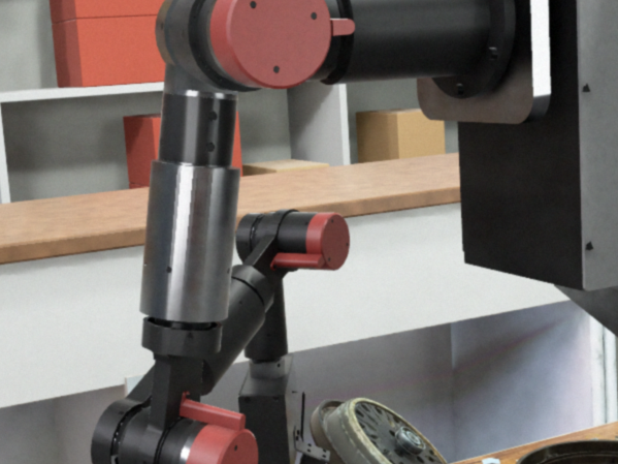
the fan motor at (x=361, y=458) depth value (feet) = 4.0
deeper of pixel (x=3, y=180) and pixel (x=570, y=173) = pixel (x=3, y=180)
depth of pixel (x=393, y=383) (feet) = 6.3
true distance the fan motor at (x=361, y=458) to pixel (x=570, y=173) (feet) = 1.6
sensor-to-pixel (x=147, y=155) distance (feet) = 9.5
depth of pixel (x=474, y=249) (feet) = 3.2
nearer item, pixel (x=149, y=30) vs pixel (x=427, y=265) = pixel (x=427, y=265)
